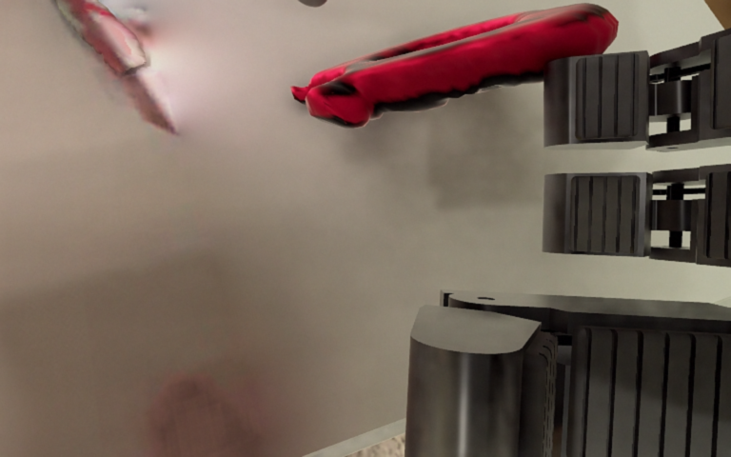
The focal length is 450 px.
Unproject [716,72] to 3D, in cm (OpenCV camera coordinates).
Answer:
(8.1, -3.6, 10.4)

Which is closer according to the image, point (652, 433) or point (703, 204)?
point (652, 433)

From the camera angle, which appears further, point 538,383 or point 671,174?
point 671,174

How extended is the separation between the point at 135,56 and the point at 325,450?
6.68 inches

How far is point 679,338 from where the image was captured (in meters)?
0.065

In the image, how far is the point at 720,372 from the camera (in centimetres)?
6.5

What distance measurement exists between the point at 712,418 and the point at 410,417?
1.87 inches

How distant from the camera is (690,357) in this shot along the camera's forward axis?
0.066m

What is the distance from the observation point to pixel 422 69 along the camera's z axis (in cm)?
12.9

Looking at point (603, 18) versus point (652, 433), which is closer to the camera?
point (652, 433)

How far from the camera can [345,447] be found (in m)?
0.153

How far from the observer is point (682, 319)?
2.66 inches

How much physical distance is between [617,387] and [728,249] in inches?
2.54

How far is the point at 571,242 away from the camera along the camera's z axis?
0.124m

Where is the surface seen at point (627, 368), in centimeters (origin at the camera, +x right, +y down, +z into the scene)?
(3.8, 2.0, 6.6)

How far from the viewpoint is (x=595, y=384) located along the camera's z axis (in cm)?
6.6

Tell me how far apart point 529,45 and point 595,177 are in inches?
1.58
